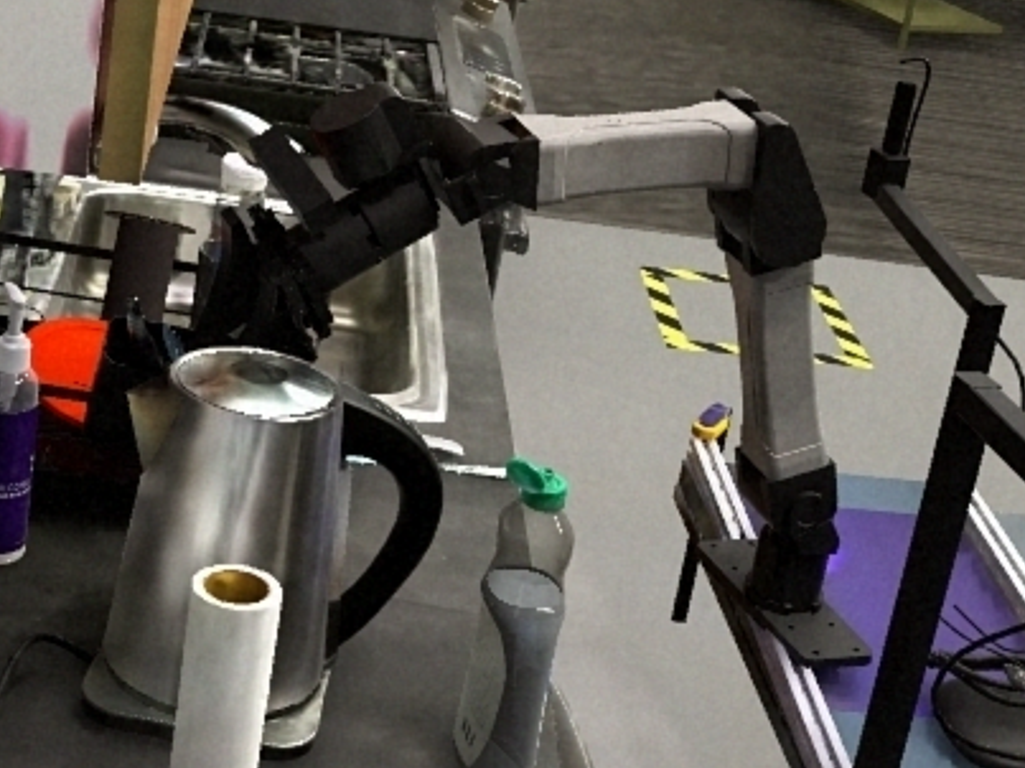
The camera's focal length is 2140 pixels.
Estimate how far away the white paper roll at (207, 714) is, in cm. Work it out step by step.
Physical size ≈ 5.2 cm
Endpoints: (175, 711), (264, 722)
Size in pixels = √((264 - 175)² + (722 - 711)²) = 90 px
Depth = focal length · physical size / size in pixels = 2140 · 5.2 / 90 = 123.6 cm
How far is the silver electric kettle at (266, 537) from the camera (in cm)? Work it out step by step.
Physical size ≈ 21.0 cm
Endpoints: (130, 524), (424, 552)
Size in pixels = √((424 - 130)² + (552 - 524)²) = 295 px
Depth = focal length · physical size / size in pixels = 2140 · 21.0 / 295 = 152.3 cm
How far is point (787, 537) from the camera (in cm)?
180.0
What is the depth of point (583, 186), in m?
1.619
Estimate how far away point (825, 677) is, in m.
1.810
